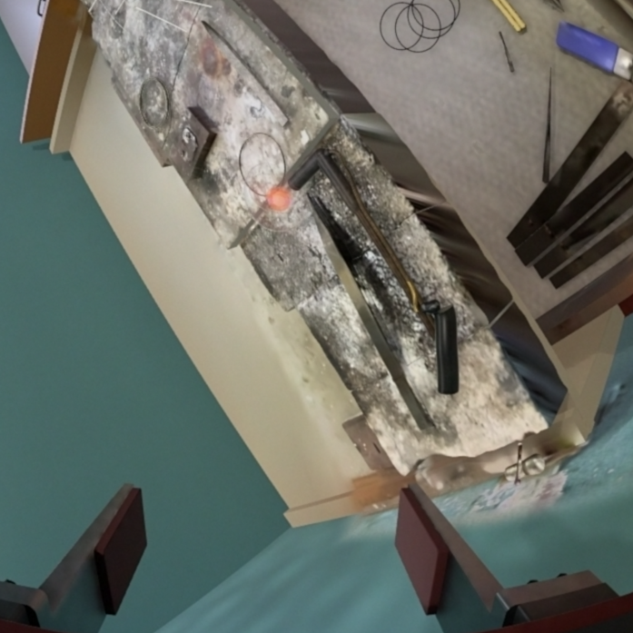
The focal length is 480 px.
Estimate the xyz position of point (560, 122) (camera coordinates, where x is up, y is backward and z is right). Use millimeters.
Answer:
(200, -433, 259)

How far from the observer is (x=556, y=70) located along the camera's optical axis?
41.6 cm

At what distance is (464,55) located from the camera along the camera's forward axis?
0.467 m

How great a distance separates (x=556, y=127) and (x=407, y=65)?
7.37 inches

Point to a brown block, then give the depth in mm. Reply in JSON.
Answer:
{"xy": [191, 153], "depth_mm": 479}

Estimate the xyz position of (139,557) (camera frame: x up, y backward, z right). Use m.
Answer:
(-0.079, -0.137, -0.057)

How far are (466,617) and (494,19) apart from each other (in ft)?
1.768

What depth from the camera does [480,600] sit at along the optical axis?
91 mm

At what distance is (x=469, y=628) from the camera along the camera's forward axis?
0.094 metres

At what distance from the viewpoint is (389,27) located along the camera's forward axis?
50.4 cm

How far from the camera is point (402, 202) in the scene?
0.372m

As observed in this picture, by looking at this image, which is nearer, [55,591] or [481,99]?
[55,591]

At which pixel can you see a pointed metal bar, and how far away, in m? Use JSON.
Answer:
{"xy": [380, 327], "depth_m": 0.417}

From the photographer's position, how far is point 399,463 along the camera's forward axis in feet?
1.526

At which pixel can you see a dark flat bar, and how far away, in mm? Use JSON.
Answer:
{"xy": [565, 174], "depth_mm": 446}

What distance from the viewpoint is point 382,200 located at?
38.2cm

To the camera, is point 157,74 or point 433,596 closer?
point 433,596

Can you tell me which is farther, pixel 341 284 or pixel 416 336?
pixel 341 284

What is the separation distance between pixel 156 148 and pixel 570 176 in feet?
1.579

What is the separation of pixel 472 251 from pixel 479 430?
0.496ft
